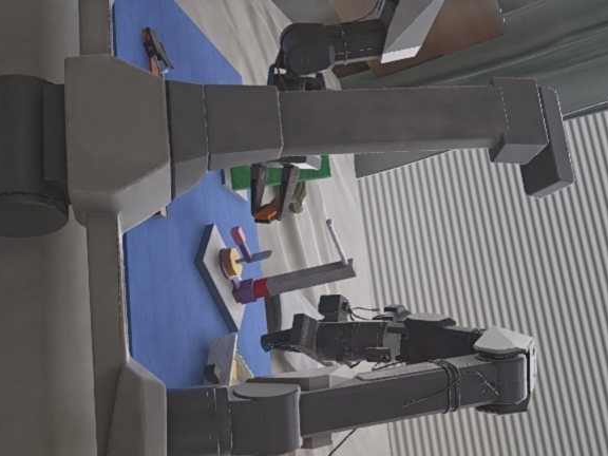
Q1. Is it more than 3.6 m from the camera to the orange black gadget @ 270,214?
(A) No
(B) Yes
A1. A

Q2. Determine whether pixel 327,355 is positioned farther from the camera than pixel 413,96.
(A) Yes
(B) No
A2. A

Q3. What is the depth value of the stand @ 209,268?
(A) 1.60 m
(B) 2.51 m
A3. A

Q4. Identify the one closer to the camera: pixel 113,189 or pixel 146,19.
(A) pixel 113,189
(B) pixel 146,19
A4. A

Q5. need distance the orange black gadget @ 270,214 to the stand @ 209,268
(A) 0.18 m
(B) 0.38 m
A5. A

